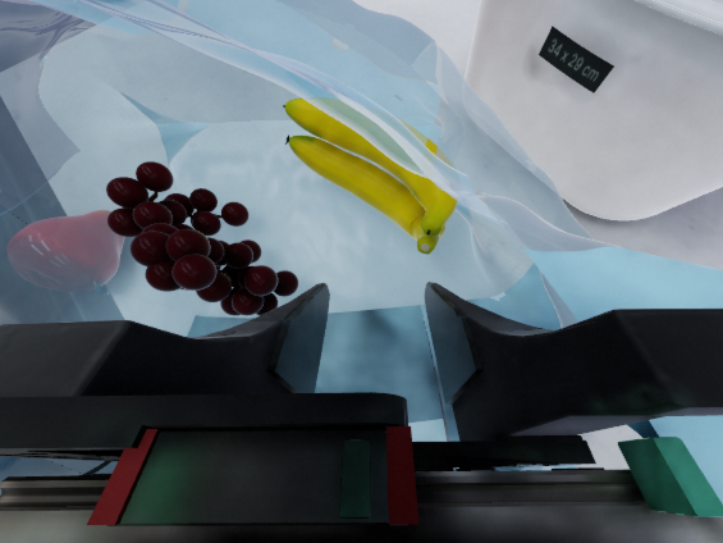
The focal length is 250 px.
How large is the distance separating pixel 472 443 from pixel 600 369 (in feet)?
0.143

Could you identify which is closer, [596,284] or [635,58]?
[596,284]

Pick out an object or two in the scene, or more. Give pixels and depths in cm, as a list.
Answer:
- dark red fake grapes (182, 265): 13.7 cm

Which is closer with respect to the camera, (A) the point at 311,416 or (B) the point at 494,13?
(A) the point at 311,416

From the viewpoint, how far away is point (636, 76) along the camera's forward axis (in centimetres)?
13.1

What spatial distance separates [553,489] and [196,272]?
15.7 cm

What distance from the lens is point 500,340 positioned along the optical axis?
65 millimetres

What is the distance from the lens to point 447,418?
156mm

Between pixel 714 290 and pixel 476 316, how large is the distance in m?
0.060

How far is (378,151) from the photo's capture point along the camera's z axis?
19.3 centimetres

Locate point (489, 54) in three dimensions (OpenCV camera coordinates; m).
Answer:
(0.104, -0.175, 0.198)

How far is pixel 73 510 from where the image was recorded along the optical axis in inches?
1.19

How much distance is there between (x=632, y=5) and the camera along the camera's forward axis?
0.117 m

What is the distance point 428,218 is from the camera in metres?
0.154

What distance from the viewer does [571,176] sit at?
19.9cm

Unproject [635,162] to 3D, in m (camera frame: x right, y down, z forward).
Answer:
(0.182, -0.073, 0.157)

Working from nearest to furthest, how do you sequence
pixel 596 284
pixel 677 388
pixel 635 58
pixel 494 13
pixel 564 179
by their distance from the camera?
pixel 677 388
pixel 596 284
pixel 635 58
pixel 494 13
pixel 564 179

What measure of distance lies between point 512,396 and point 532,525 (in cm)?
4.1
